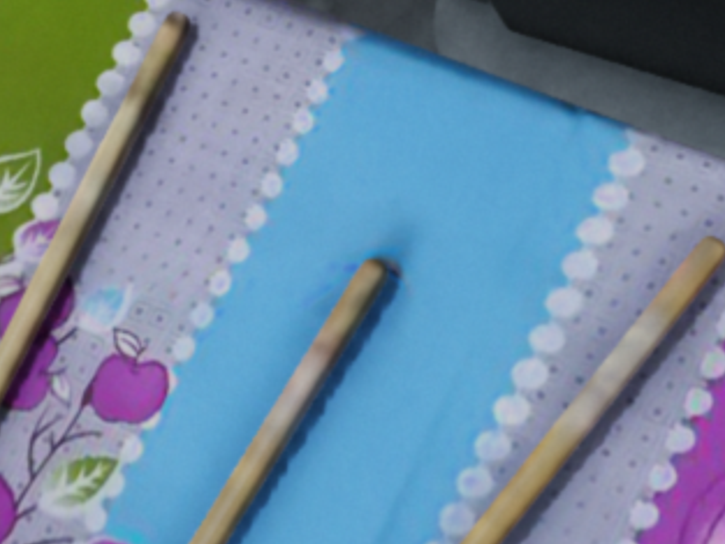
Question: Between the point at (163, 415) and the tan wooden chopstick seen at (675, 299), what's the distance in cm?
Answer: 12.0

Question: Could you estimate how far the tan wooden chopstick seen at (675, 299) is from the camera in cm?
Answer: 35.0

Question: Does the point at (508, 21) or the point at (137, 528) sit farther from the camera?
Answer: point at (508, 21)

